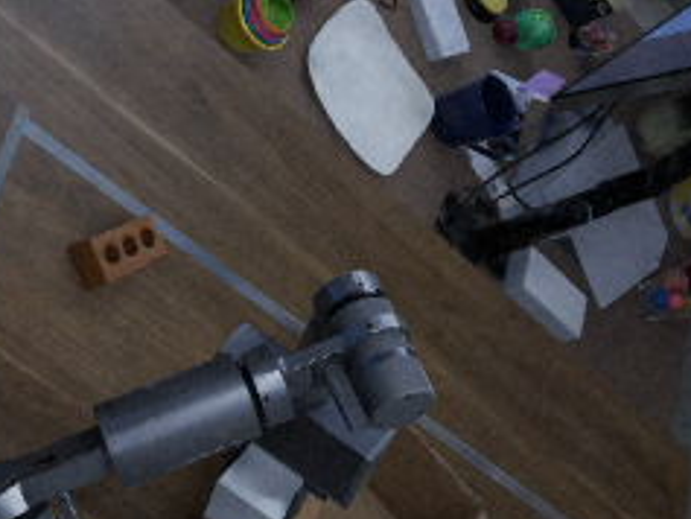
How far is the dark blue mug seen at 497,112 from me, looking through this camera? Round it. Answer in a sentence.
Its depth is about 2.5 m.
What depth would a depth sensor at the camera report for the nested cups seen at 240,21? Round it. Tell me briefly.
Roughly 2.2 m.
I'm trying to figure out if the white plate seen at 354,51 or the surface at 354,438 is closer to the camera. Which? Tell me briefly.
The surface at 354,438, it seems.
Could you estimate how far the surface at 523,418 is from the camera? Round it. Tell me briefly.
2.4 m or so.
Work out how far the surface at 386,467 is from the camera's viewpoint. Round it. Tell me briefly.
Estimated at 2.1 m.
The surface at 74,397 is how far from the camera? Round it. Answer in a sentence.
The surface at 74,397 sits about 1.9 m away.
